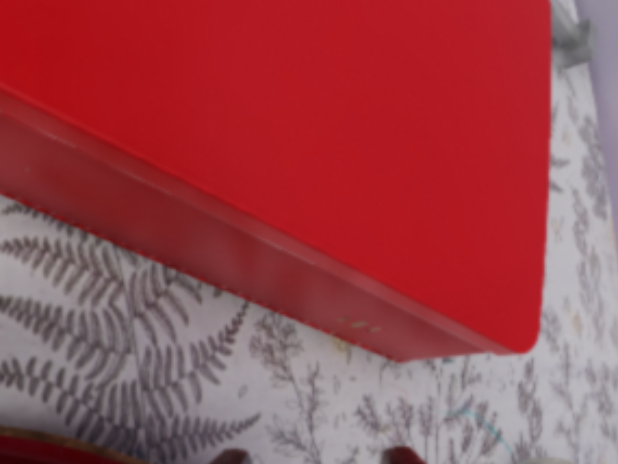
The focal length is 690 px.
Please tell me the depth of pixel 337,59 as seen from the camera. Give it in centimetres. Seen from the camera, pixel 337,59 lies at a depth of 21.7 cm.
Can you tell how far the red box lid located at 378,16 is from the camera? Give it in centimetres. The red box lid located at 378,16 lies at roughly 23.5 cm from the camera.
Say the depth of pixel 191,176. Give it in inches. Pixel 191,176 sits 6.8 in from the camera.
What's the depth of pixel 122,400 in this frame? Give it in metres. From where the picture was taken, pixel 122,400 is about 0.219 m away.
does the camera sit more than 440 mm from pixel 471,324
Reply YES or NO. NO.
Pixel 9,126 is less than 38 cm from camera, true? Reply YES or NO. YES.
